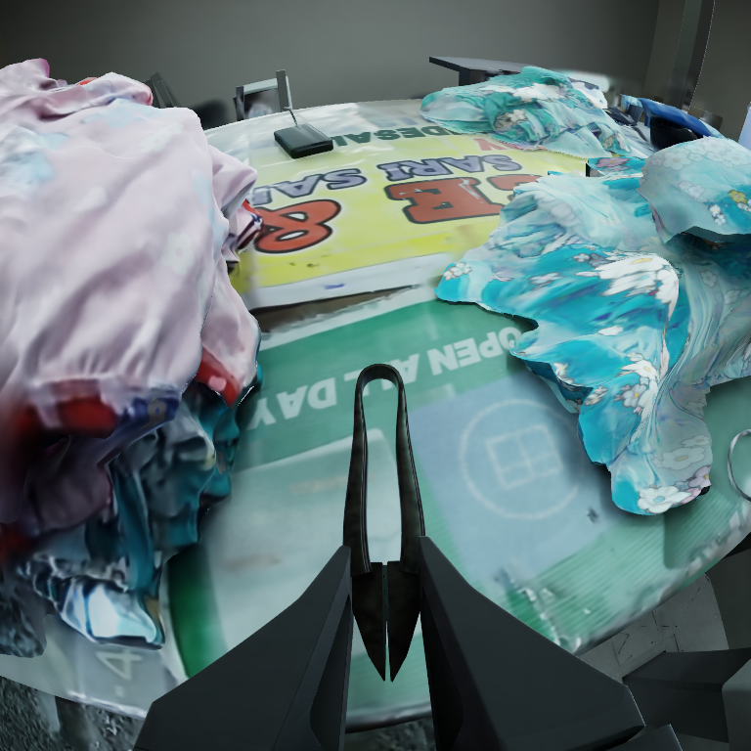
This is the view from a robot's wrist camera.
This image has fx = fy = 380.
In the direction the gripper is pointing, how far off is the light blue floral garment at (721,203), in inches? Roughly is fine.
I'd say 3 inches.
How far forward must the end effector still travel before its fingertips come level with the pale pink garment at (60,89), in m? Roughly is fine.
About 0.11 meters.
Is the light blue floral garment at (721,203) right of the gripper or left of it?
I'm going with right.
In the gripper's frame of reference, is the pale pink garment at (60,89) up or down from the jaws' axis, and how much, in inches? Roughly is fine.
Move 9 inches up.
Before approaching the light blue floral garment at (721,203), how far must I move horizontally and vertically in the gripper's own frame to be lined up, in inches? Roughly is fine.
It's 8 inches right and 5 inches up.
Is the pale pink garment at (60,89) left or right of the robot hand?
Should be left.
